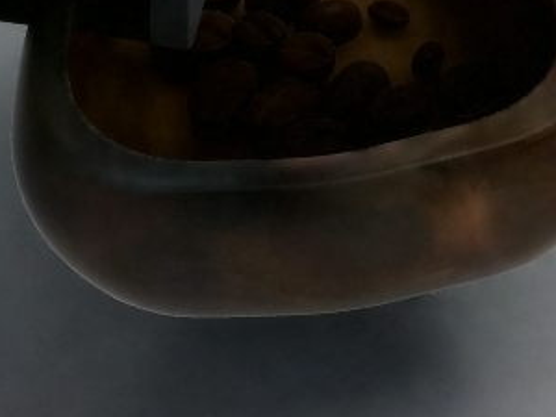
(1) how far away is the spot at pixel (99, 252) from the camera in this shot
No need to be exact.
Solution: 18 inches
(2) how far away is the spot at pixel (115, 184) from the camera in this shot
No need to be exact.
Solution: 18 inches
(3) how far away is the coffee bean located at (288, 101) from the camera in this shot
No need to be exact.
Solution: 19 inches
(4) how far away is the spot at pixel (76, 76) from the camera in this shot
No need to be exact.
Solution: 19 inches
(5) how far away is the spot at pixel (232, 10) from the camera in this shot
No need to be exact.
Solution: 20 inches
